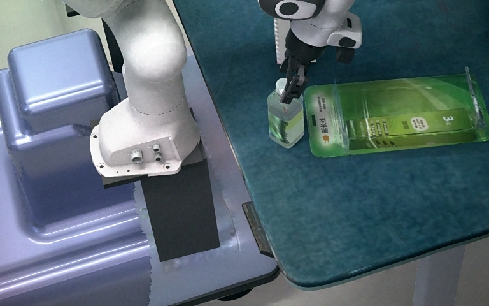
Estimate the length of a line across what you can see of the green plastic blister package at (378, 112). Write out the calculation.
Real span ~ 36.6 cm
Edge pixels: (306, 120), (484, 102)
Apparent span = sqrt((484 - 306)**2 + (120 - 102)**2) = 179 px
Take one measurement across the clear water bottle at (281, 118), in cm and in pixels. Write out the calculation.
Real span ~ 6.9 cm
Edge pixels: (268, 119), (303, 117)
Apparent span = sqrt((303 - 268)**2 + (119 - 117)**2) = 35 px
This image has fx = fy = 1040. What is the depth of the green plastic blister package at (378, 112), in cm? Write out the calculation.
Distance = focal length * real span / apparent span = 1040 * 36.6 / 179 = 212.6 cm
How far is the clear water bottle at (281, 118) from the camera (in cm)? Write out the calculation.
Distance = focal length * real span / apparent span = 1040 * 6.9 / 35 = 205.0 cm
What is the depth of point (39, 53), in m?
2.257
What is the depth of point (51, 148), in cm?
224.0
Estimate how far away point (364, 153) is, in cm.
207.4
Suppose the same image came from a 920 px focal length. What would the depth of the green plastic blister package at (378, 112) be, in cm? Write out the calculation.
Distance = focal length * real span / apparent span = 920 * 36.6 / 179 = 188.1 cm
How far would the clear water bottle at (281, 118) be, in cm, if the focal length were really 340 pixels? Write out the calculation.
Distance = focal length * real span / apparent span = 340 * 6.9 / 35 = 67.0 cm
